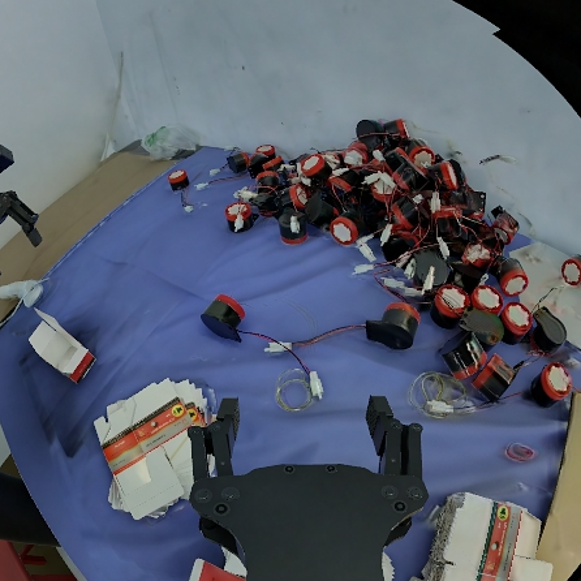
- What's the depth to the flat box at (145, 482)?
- 301 mm
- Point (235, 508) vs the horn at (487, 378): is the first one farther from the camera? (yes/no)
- no
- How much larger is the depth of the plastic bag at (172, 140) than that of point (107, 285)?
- 337 mm
